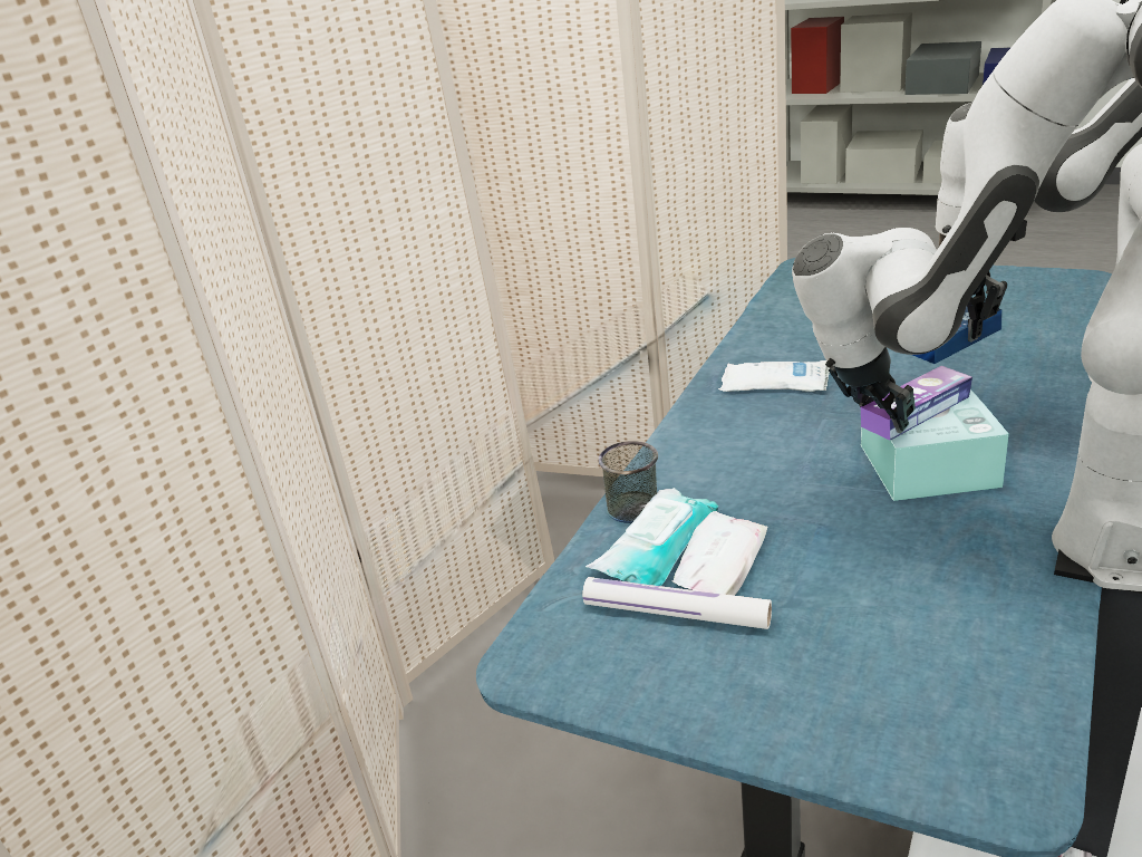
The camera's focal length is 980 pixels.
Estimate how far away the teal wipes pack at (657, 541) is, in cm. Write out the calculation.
True size: about 8.6 cm
Opposite edges: (635, 520), (676, 560)
Size in the image = sqrt((676 - 635)^2 + (560 - 520)^2) = 57 px
Depth = focal length * true size / size in the image = 980 * 8.6 / 57 = 147.9 cm
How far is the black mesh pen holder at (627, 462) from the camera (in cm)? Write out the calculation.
True size: about 12.8 cm
Opposite edges: (628, 441), (628, 523)
Size in the image = 523 - 441 = 82 px
Depth = focal length * true size / size in the image = 980 * 12.8 / 82 = 153.0 cm
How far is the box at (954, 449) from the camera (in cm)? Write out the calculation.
True size: about 19.2 cm
Opposite edges: (878, 476), (1005, 431)
Size in the image = sqrt((1005 - 878)^2 + (476 - 431)^2) = 135 px
Depth = focal length * true size / size in the image = 980 * 19.2 / 135 = 139.4 cm
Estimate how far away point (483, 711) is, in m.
2.226
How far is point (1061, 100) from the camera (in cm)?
103.6
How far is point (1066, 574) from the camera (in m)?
1.288
